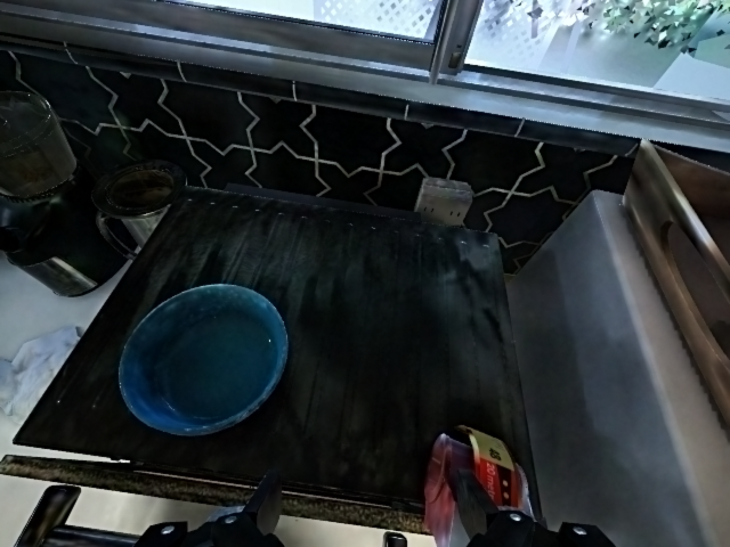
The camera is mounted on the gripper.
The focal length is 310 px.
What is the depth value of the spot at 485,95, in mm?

445 millimeters

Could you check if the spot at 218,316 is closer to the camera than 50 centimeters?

yes

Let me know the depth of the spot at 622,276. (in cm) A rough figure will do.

32 centimeters

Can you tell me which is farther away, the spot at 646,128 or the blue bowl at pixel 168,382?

the spot at 646,128

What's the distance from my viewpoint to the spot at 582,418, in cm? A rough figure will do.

33 centimeters

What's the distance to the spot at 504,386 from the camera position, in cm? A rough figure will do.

30 centimeters

